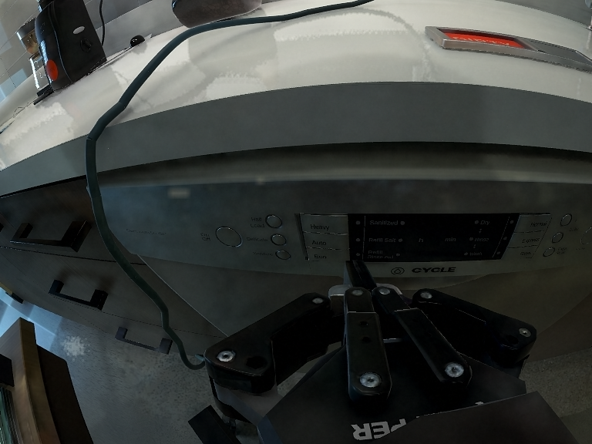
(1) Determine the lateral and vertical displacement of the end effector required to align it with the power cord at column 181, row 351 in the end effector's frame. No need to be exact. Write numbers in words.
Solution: Left seven inches and down six inches.
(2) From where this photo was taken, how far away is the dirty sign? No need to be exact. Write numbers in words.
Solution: Six inches.
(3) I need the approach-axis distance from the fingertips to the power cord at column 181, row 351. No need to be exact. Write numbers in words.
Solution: Four inches.
